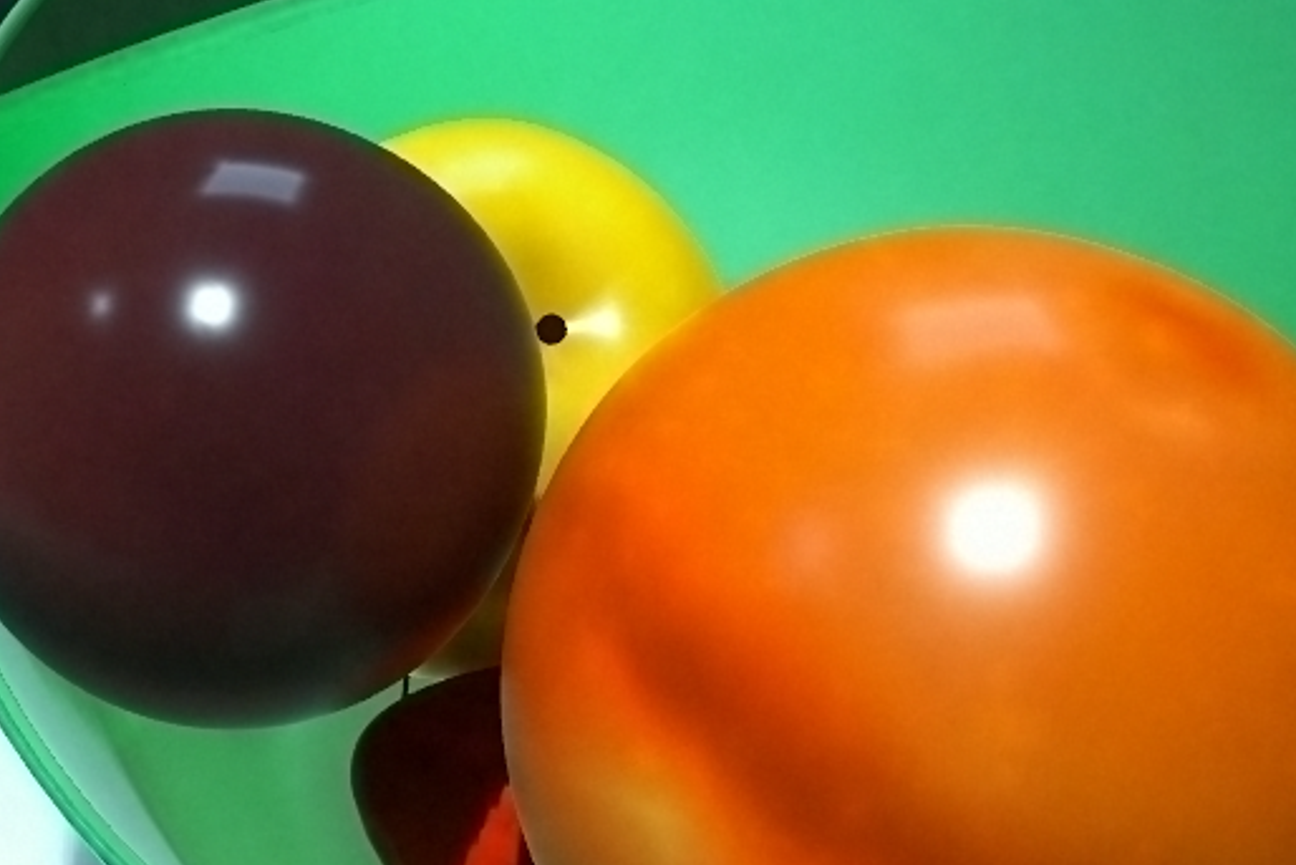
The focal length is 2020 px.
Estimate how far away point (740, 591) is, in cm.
13.4
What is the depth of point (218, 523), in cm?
15.0
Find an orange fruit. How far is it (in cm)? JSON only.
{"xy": [815, 654], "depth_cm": 13.0}
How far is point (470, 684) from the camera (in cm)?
20.2
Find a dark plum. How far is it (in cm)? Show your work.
Pixel: (152, 477)
Edge pixels: (95, 695), (372, 141)
Size in the image = √((372 - 95)² + (695 - 141)²) = 619 px
True size ≈ 5.0 cm
Depth = focal length · true size / size in the image = 2020 · 5.0 / 619 = 16.3 cm
